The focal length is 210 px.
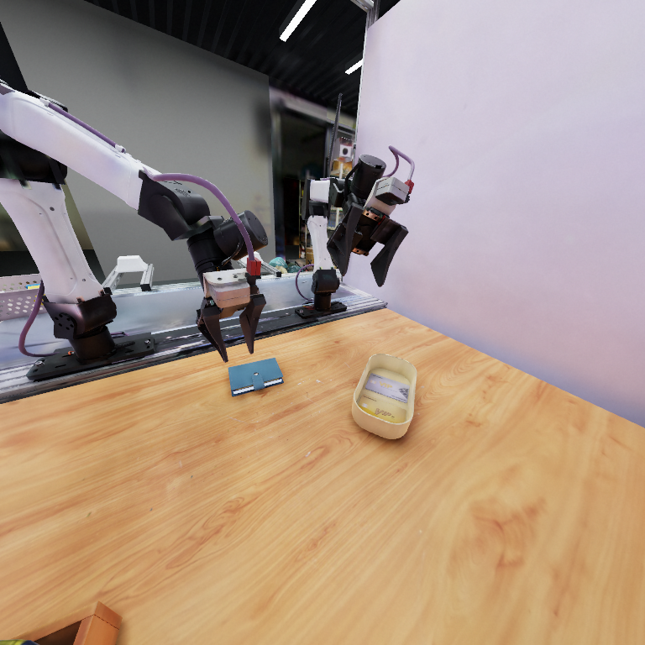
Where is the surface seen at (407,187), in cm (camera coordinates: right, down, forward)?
(14.6, -23.1, 36.3)

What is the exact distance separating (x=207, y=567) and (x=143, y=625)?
0.05m

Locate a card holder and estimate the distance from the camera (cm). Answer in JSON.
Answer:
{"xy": [269, 368], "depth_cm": 47.4}

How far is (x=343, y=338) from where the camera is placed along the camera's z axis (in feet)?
2.08

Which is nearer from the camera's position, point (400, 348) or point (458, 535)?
point (458, 535)

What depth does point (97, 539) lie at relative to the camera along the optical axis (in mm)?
230

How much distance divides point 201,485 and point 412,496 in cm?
28.2

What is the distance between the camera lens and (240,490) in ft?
0.91

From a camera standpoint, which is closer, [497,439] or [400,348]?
[497,439]

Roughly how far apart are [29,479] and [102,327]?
11.75 inches

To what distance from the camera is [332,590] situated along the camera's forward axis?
0.21 m

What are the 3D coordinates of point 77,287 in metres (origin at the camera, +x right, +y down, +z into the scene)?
(-0.452, -0.064, 0.391)

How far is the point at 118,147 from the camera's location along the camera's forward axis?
0.964ft

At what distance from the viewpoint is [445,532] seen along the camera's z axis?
252 mm

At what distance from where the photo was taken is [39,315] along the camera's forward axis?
2.120 feet

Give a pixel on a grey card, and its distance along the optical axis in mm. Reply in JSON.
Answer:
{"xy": [379, 380], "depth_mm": 469}

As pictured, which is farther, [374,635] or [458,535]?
[458,535]

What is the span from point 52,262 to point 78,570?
44.1 cm

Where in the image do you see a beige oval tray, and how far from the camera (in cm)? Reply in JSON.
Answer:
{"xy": [370, 422], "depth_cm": 34.7}

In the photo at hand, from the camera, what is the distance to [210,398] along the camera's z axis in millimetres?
408
